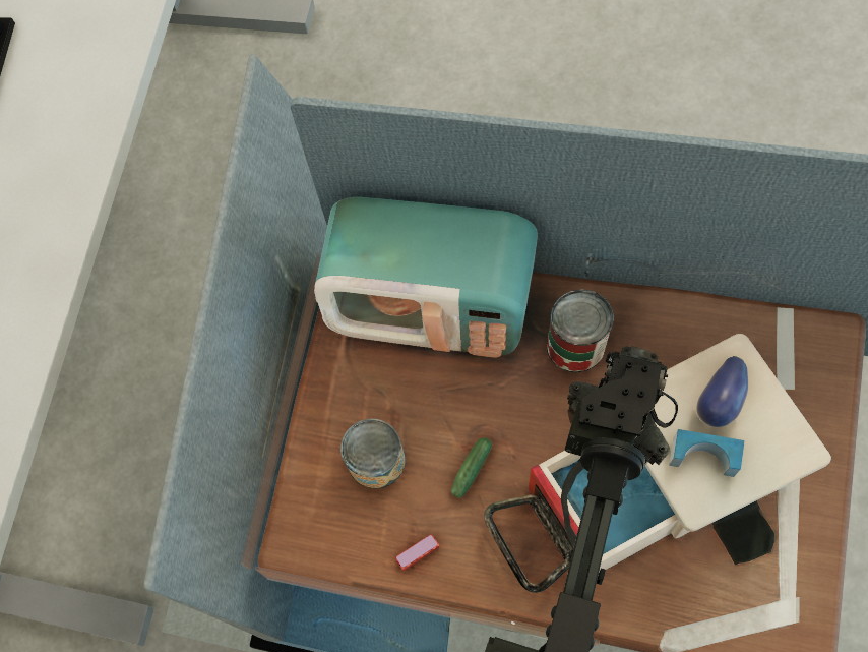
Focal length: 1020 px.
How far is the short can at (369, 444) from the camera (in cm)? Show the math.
Actual size ≈ 8.0 cm
Endpoints: (358, 422), (389, 484)
Apparent size = √((389 - 358)² + (484 - 422)²) = 69 px
Depth = focal length · actual size / apparent size = 1020 · 8.0 / 69 = 118.3 cm
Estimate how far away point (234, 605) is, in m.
1.164
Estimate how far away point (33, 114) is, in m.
1.327
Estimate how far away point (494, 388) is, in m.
1.153
